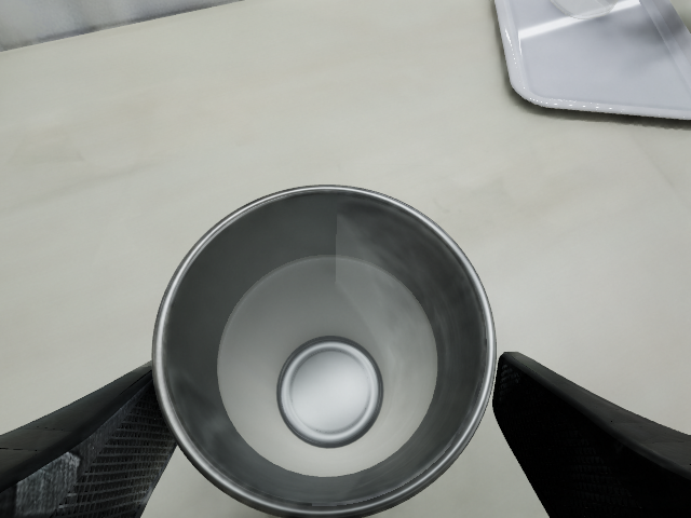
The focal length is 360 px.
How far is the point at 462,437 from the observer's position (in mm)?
81

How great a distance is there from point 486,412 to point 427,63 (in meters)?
0.311

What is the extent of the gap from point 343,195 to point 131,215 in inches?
8.11

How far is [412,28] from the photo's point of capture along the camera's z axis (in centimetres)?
37.5

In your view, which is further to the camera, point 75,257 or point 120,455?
point 75,257

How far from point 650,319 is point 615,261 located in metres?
0.042

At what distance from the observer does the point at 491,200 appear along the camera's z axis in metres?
0.271

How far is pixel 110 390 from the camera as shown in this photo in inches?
3.46

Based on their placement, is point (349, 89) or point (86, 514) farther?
point (349, 89)

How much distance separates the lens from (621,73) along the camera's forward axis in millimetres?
345

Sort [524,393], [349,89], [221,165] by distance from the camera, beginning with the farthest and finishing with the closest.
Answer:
[349,89], [221,165], [524,393]

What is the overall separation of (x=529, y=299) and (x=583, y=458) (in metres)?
0.169

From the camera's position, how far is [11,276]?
23.0cm

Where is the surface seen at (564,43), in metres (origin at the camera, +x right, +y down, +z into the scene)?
(0.222, -0.218, 0.366)

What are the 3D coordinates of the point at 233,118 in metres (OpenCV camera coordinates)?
(-0.094, -0.119, 0.304)

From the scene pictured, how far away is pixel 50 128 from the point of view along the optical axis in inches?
11.49

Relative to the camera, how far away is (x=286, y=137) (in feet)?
0.969

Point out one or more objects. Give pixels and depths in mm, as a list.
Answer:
- metal cup (276, 309): 132 mm
